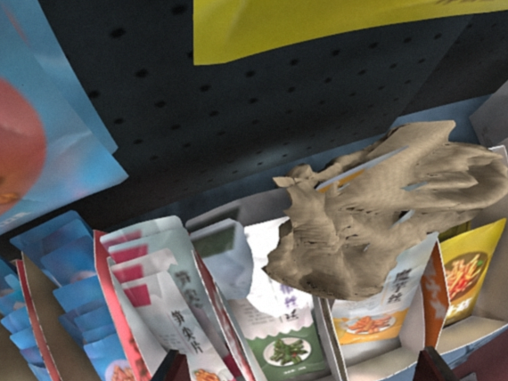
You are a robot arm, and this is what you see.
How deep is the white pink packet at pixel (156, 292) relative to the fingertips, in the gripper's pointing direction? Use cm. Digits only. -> 10.7
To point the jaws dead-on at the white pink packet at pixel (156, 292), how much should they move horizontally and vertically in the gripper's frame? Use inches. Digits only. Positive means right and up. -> -3.9, -0.7
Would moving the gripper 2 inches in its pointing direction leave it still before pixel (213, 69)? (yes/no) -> yes
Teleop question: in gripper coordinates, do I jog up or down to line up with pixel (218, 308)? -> down
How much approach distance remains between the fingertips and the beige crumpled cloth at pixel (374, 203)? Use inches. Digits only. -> 3.0
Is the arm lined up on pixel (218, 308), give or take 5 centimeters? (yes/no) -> no
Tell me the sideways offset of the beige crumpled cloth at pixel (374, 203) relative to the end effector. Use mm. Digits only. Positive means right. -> 42
